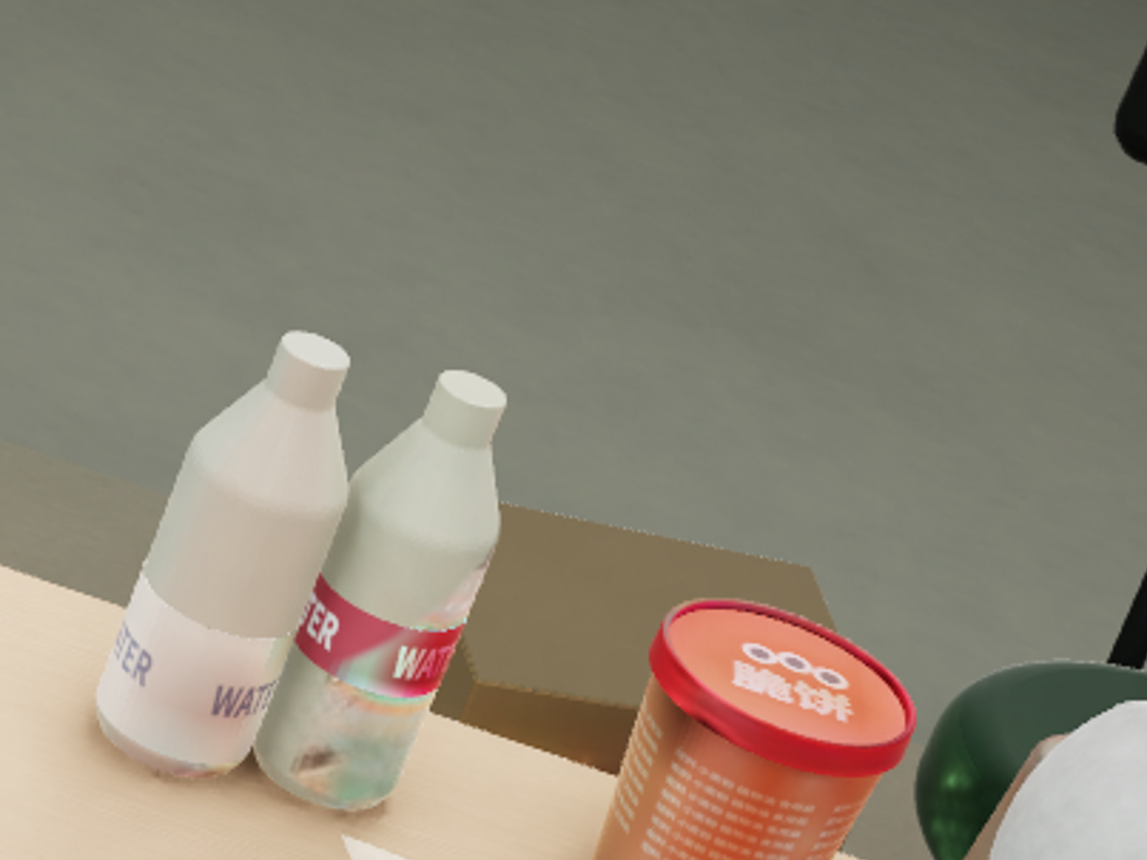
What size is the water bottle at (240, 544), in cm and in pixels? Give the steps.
True span ~ 14.6 cm
Opposite edges: (155, 768), (292, 410)
Apparent span = sqrt((292 - 155)**2 + (768 - 410)**2) = 383 px
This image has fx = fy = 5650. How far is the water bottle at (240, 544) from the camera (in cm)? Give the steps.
Distance from the camera = focal length * true span / apparent span = 5650 * 14.6 / 383 = 215.4 cm
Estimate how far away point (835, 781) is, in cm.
205.8
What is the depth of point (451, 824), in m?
2.117
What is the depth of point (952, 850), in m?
2.801
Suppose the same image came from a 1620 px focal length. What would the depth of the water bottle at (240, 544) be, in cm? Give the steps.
Distance from the camera = focal length * true span / apparent span = 1620 * 14.6 / 383 = 61.8 cm
